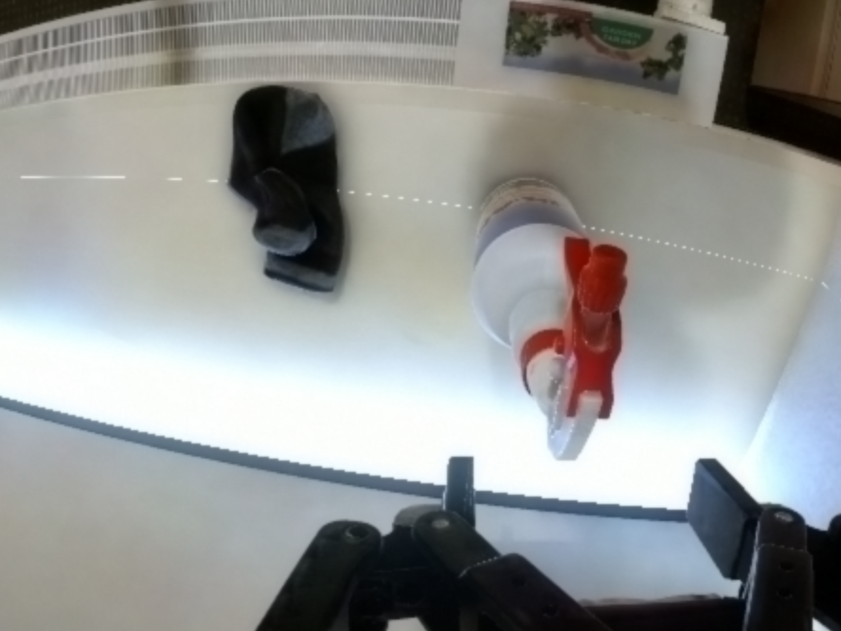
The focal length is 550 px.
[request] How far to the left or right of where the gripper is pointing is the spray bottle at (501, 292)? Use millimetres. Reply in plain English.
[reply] With respect to the gripper tips, the lateral displacement of the spray bottle at (501, 292) is 21 mm to the left.
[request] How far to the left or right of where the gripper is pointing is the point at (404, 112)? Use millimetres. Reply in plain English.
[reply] With respect to the gripper tips, the lateral displacement of the point at (404, 112) is 97 mm to the left.
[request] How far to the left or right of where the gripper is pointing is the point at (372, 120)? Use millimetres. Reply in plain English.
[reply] With respect to the gripper tips, the lateral displacement of the point at (372, 120) is 124 mm to the left.
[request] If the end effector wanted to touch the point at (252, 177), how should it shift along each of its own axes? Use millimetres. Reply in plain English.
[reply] The hand-frame displacement from the fingertips to the point at (252, 177) is 227 mm to the left, 122 mm up and 292 mm forward.
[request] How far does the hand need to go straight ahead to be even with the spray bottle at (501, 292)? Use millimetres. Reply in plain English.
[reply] Only counting the approach direction, the spray bottle at (501, 292) is forward of the fingertip plane by 163 mm.
